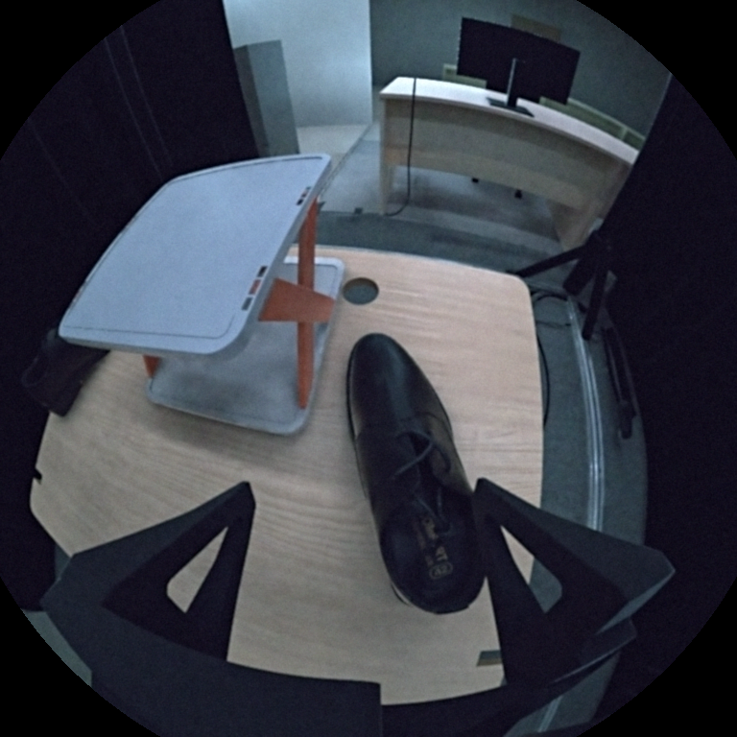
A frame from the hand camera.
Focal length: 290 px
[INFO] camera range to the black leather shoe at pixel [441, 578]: 20.1cm
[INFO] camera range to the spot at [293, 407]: 30.6cm
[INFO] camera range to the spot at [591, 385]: 101.3cm
